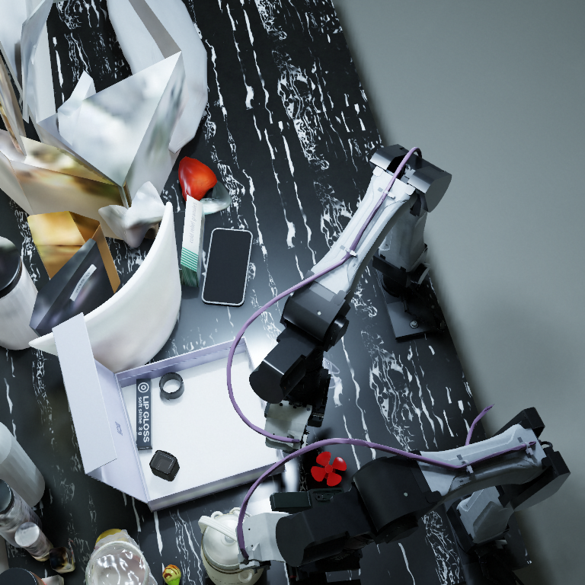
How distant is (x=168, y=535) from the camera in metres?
1.767

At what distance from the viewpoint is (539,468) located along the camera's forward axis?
1320 millimetres

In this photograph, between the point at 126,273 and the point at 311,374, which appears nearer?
the point at 311,374

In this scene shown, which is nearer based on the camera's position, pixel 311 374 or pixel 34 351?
pixel 311 374

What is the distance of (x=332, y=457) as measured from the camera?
5.970ft

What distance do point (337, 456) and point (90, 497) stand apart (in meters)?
0.406

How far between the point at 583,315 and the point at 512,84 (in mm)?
622

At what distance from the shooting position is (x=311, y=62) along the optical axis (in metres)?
2.161

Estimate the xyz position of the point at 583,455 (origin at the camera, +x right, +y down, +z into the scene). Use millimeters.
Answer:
(599, 334, 2281)

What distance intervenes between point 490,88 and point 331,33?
0.627m

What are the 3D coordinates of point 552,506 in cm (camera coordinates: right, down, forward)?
(52.4, 43.0, 223.6)

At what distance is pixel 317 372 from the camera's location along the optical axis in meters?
1.592

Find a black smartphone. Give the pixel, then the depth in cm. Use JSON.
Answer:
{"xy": [222, 287], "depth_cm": 194.5}

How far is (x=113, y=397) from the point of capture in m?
1.771

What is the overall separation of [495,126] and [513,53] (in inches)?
8.65

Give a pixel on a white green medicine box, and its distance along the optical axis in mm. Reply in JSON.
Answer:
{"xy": [193, 260], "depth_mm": 1895}

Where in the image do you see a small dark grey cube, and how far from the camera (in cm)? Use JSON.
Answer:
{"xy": [161, 462], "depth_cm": 177.0}

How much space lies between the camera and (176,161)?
81.42 inches

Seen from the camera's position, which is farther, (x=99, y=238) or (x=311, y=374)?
(x=99, y=238)

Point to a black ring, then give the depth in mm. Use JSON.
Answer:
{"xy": [164, 380], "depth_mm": 1860}

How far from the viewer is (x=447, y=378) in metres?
1.877
